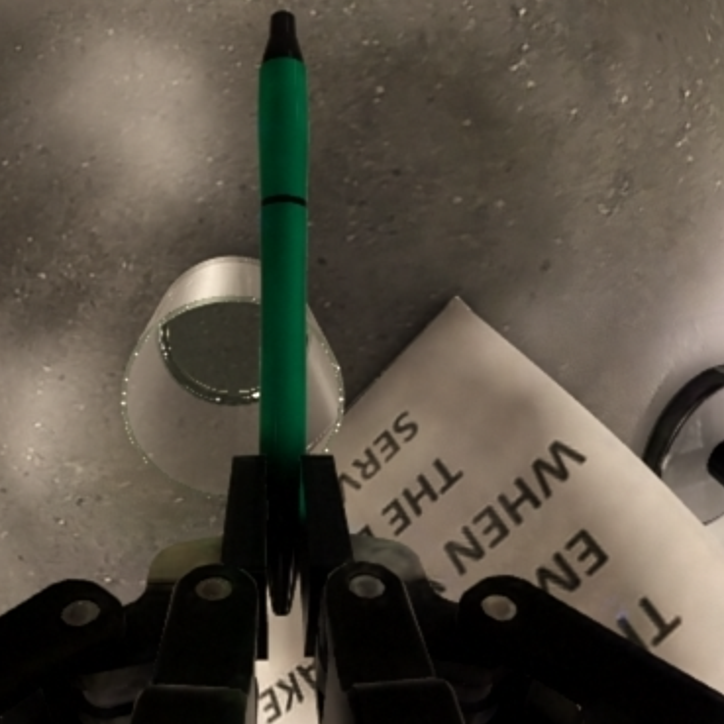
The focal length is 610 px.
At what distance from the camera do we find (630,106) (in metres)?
0.29

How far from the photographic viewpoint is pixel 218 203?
27.4 cm

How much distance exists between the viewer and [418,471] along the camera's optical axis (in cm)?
26.5

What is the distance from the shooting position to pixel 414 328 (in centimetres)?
31.5

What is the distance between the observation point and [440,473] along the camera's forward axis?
257 mm

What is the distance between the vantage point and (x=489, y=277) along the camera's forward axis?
1.026 ft

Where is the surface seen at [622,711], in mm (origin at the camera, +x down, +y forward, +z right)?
(41, 62, 33)

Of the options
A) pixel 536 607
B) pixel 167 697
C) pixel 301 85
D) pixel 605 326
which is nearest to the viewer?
pixel 167 697

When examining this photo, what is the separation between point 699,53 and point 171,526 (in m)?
0.41

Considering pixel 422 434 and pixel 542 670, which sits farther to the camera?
pixel 422 434

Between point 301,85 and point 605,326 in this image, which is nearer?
point 301,85

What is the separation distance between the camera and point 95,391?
29.3cm

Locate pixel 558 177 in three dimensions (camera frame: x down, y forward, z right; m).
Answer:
(-0.096, 0.301, 0.105)

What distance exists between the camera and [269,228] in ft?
0.41

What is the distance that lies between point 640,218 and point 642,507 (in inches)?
7.45

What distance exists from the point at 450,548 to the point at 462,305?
0.12m

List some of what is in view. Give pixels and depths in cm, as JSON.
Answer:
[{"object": "green pen", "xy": [283, 244], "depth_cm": 12.5}, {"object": "black stand", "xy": [707, 426], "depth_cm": 35.7}]

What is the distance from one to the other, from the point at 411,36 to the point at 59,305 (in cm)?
21.5
